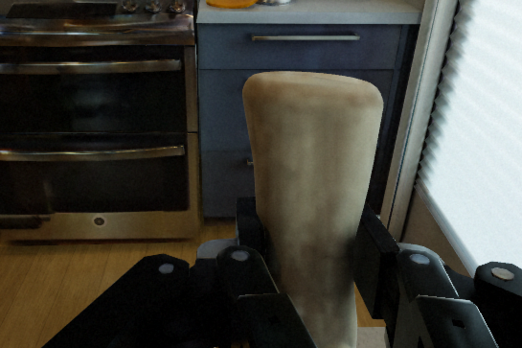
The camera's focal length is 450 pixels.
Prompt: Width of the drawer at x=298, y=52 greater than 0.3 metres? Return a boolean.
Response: False

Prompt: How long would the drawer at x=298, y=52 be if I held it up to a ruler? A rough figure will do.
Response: 0.6 metres

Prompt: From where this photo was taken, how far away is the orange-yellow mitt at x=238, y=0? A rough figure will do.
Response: 1.4 metres

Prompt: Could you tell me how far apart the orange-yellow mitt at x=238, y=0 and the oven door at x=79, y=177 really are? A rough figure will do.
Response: 0.8 metres

